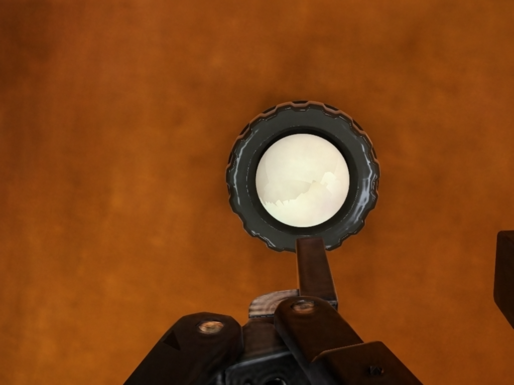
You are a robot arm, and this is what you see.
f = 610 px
How wide should I open the fingers to get around the white ball?
3.4 cm
What depth would a depth sensor at the camera report for the white ball?
21.5 cm
